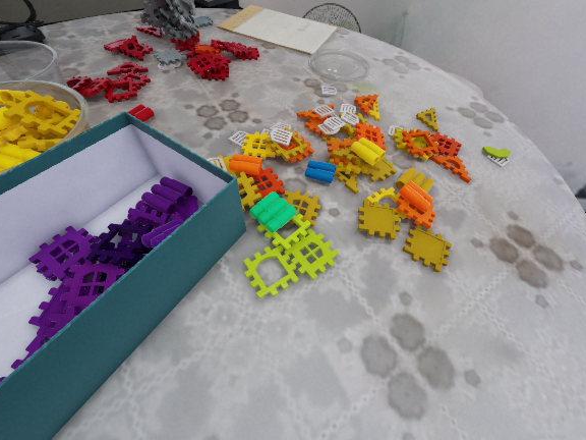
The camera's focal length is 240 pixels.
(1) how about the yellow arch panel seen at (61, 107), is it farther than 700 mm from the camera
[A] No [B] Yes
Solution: A
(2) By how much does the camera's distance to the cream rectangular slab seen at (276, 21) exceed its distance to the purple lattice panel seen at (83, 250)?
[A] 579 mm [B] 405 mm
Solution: B
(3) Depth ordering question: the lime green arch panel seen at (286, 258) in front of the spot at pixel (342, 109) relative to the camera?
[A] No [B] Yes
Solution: B
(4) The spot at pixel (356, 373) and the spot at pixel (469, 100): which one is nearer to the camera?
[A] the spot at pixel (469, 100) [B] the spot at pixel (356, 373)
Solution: B
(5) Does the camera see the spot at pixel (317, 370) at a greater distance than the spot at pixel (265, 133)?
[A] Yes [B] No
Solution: B
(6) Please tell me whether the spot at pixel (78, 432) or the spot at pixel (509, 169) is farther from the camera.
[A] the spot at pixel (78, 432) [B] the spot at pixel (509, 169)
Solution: B
